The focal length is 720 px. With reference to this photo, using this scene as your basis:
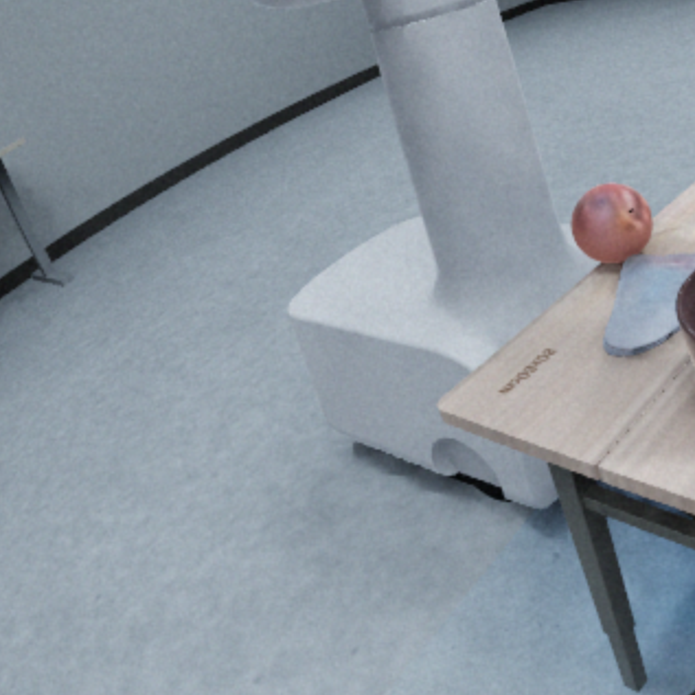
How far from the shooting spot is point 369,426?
1130 mm

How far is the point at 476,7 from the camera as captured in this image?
74.4 cm

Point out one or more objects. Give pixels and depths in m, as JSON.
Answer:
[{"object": "orange red round fruit", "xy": [606, 215], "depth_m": 0.558}]

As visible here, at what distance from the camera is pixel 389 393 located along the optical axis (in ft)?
3.380

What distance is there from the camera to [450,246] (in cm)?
89.1

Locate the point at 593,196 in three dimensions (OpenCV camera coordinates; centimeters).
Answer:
(20.3, -12.9, 57.1)

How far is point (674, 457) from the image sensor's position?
15.00 inches

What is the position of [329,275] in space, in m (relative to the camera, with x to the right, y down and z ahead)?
(-0.031, -0.121, 1.215)

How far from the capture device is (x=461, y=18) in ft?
2.427

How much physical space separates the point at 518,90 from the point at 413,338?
0.341m

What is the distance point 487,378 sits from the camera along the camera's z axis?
52.7 cm

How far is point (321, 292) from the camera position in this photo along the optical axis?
116.6 centimetres
